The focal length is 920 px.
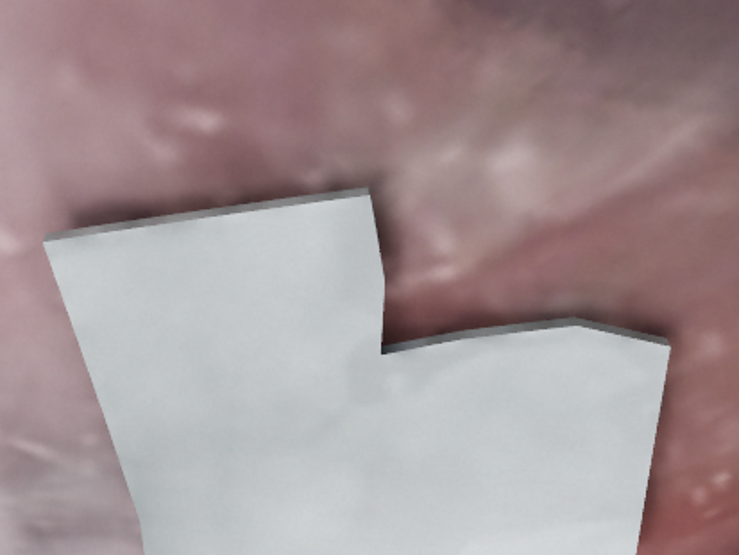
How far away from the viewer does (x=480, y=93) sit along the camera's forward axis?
0.224 feet

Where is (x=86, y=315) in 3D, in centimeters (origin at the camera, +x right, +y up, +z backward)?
(-2.5, -0.3, -7.8)

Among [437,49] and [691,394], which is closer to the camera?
[437,49]

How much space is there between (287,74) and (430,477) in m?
0.049

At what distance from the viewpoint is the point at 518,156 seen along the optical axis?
7.2 cm

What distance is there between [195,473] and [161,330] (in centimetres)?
2.1

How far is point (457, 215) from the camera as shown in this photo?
2.99 inches

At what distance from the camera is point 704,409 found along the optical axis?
3.71 inches

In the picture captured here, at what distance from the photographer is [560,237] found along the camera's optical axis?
0.078 m

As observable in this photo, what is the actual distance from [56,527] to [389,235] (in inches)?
2.28

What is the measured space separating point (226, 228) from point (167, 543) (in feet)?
0.149

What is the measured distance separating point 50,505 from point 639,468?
0.213ft

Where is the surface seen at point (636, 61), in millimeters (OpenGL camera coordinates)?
(19, 15, -67)

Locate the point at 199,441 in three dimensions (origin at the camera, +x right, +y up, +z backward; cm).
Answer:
(-1.7, -1.6, -9.0)

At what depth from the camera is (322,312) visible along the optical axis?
8.0cm

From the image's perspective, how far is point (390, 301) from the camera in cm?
8.2

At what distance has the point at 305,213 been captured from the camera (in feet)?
0.238

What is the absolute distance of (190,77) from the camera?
66mm
